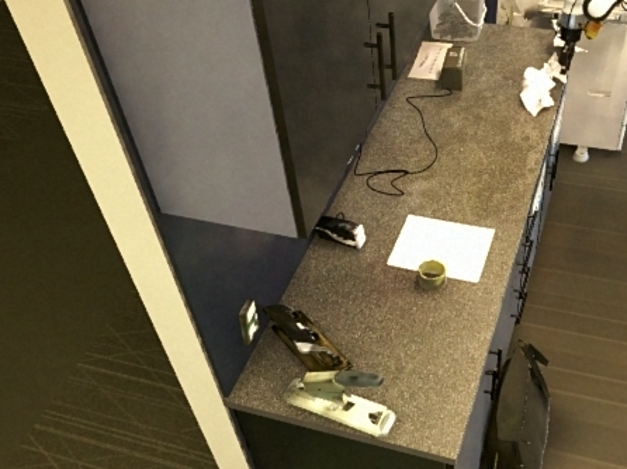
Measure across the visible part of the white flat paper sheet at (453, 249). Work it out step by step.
Real size ≈ 28.3 cm
Edges: (398, 238), (486, 256)
Apparent size = √((486 − 398)² + (256 − 238)²) = 90 px
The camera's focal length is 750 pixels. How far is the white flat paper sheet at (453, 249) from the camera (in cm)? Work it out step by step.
Distance from the camera = focal length × real size / apparent size = 750 × 28.3 / 90 = 235.8 cm
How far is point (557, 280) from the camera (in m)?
3.341
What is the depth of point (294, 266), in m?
2.267
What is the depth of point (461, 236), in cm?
233.8
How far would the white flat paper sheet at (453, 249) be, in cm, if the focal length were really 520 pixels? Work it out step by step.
Distance from the camera = focal length × real size / apparent size = 520 × 28.3 / 90 = 163.5 cm
